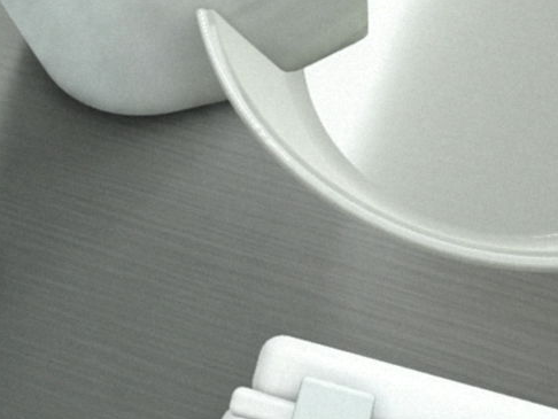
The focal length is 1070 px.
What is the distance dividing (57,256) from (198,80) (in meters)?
0.10

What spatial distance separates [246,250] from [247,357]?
4.6 centimetres

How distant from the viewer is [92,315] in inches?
18.07

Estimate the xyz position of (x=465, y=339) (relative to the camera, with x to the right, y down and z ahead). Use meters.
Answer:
(0.076, 0.053, 0.444)

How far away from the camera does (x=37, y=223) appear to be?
0.47 meters

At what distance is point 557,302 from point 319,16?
0.511 feet

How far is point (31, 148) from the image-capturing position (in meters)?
0.49

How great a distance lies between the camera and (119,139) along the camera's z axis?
48.7 centimetres

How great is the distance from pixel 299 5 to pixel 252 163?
0.08 metres

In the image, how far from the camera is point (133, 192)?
47.7 centimetres

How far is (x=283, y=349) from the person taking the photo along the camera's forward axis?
1.067 feet

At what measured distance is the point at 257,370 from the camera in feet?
1.07

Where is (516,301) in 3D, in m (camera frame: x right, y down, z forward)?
(0.098, 0.038, 0.449)

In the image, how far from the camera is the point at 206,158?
0.48 metres

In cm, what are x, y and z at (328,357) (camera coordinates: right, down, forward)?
(1.5, 4.4, 32.4)

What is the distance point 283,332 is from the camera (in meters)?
0.45
